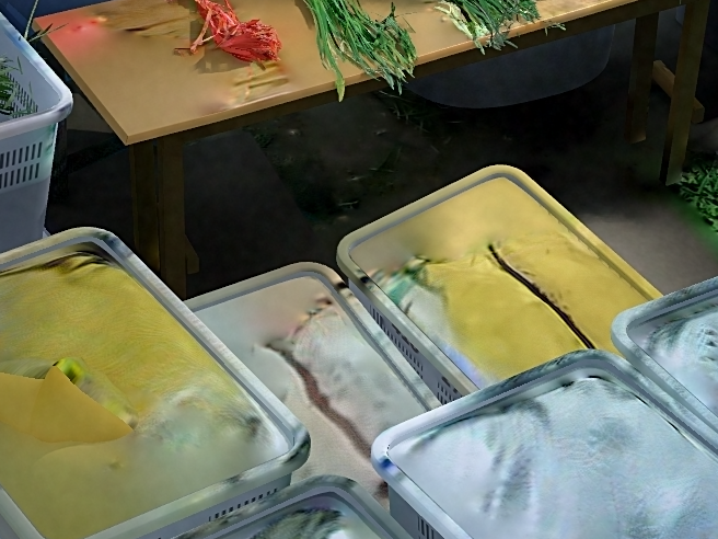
Along the viewing direction, how far away is the point at 533,101? Tell me briefly.
Close to 5.31m.
Which is nearest the camera out of the point at 629,224 and the point at 475,325? Answer in a sentence.
The point at 475,325 is closest.
Which sits further from the lens, the point at 373,103 or the point at 541,334? Answer in a sentence.
My answer is the point at 373,103.
From the camera, how far is the point at 533,21? Answer in a sentence.
It's about 4.47m away.
is the point at 81,174 closer than 3m to the camera
(Y/N)
N
